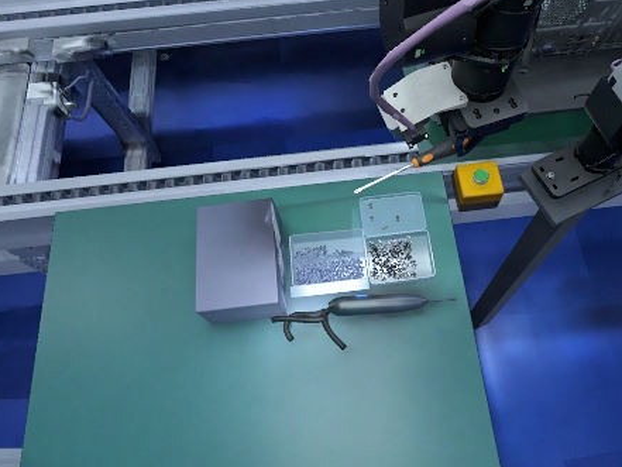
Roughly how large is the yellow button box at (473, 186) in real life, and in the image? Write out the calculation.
Physical span ≈ 9.1 cm
Edges: (453, 189), (502, 183)
Apparent span = √((502 − 453)² + (189 − 183)²) = 49 px
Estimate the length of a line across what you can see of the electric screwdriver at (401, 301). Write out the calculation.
Physical span ≈ 21.8 cm
Edges: (328, 307), (456, 298)
Apparent span = √((456 − 328)² + (307 − 298)²) = 128 px
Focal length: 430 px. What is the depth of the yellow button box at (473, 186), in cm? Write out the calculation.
Distance = focal length × physical span / apparent span = 430 × 9.1 / 49 = 79.9 cm
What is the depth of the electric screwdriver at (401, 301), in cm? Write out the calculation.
Distance = focal length × physical span / apparent span = 430 × 21.8 / 128 = 73.2 cm
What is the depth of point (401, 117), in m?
0.387
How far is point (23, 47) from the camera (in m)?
1.034
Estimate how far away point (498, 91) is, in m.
0.409
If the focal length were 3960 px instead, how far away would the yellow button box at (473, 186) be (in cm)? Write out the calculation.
Distance = focal length × physical span / apparent span = 3960 × 9.1 / 49 = 735.4 cm
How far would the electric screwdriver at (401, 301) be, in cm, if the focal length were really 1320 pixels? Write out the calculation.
Distance = focal length × physical span / apparent span = 1320 × 21.8 / 128 = 224.8 cm
